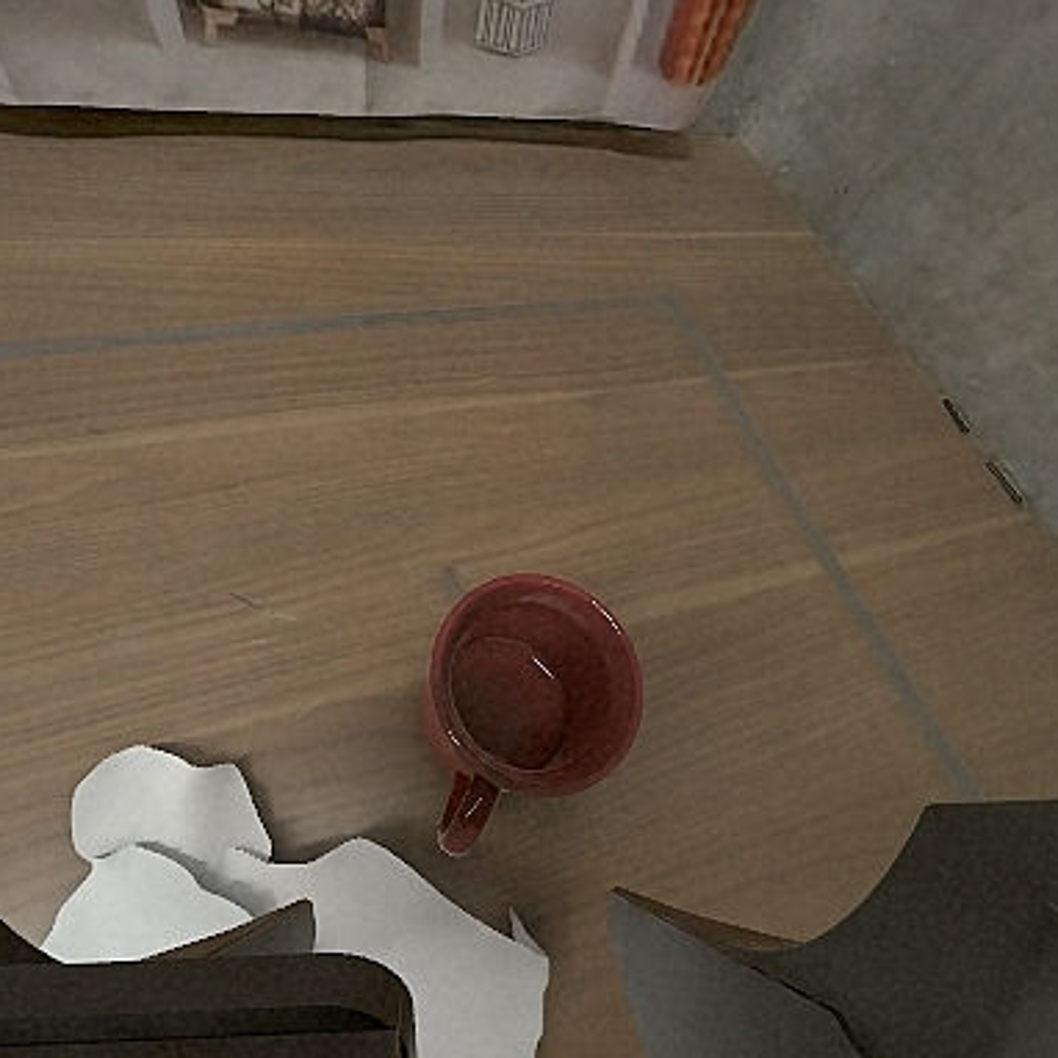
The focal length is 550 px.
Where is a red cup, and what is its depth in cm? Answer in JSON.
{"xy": [494, 699], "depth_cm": 29.4}
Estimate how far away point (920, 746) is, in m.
0.340
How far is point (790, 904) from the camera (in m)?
0.284
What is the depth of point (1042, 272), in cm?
42.5
